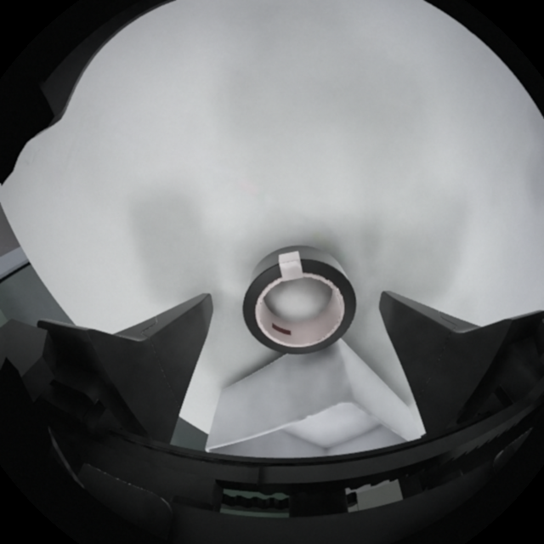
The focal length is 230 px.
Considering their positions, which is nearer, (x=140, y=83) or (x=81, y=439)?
(x=81, y=439)

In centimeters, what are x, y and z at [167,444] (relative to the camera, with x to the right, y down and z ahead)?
(-2.4, 4.0, 3.8)

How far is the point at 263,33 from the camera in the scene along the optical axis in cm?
6.8

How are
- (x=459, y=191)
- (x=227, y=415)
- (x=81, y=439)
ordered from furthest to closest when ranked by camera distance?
(x=227, y=415) > (x=459, y=191) > (x=81, y=439)

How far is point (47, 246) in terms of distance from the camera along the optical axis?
11.7cm

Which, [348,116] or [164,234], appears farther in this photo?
[164,234]

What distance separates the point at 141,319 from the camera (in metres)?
0.137

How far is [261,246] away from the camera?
114mm

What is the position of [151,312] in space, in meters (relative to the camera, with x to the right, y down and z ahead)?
(-0.078, 0.026, 0.134)

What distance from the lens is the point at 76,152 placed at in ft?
0.298

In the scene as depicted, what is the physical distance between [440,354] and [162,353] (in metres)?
0.095

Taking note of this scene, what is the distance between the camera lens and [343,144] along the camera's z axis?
0.091m

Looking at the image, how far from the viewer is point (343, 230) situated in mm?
108

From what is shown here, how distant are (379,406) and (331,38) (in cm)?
19.5

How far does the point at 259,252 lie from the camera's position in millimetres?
115

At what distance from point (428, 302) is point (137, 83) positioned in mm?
215

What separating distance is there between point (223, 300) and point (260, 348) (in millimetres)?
41

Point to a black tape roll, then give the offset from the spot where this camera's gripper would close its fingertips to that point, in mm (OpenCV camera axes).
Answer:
(278, 264), offset (-10, -18, -17)
